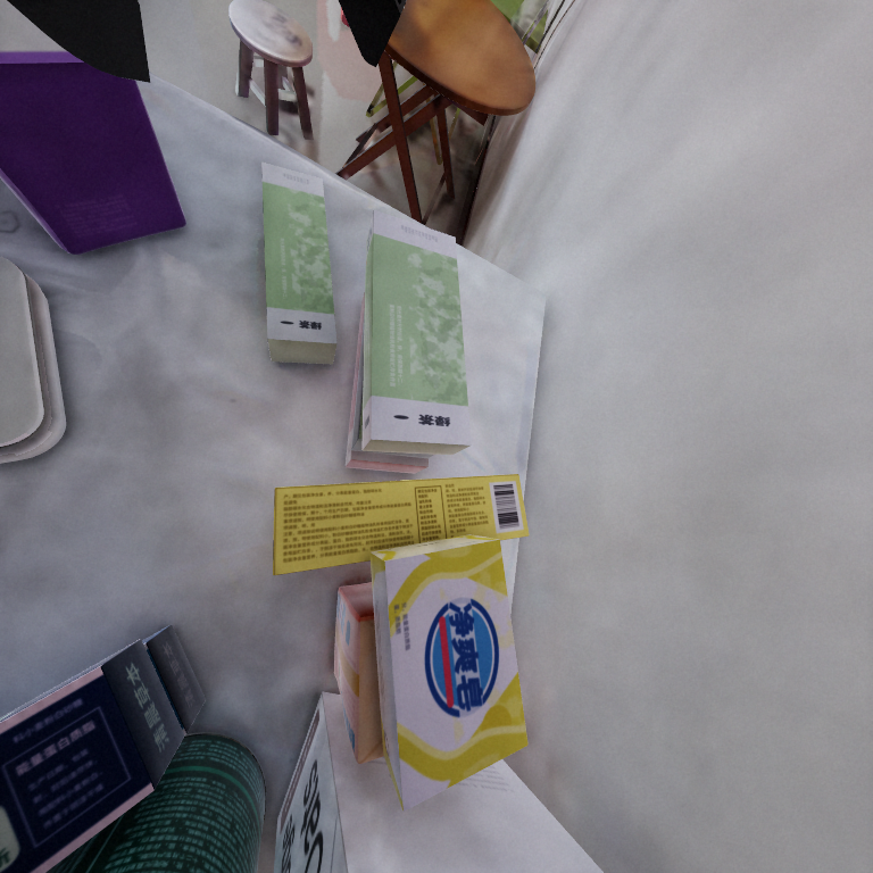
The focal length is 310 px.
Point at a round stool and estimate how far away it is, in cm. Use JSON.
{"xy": [268, 25], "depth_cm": 105.4}
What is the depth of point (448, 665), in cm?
14.1
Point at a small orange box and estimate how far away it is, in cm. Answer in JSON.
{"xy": [362, 733], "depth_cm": 15.2}
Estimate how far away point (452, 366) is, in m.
0.233
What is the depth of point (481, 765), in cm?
13.8
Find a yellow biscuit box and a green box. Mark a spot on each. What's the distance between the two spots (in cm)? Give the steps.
Yellow biscuit box: pixel (362, 525), depth ≈ 17.1 cm
Green box: pixel (412, 401), depth ≈ 21.2 cm
Difference in the image plane ≈ 7.6 cm
Depth difference = 21.2 − 17.1 = 4.1 cm
Total distance = √(difference in the image plane² + depth difference²) = √(7.6² + 4.1²) = 8.6 cm
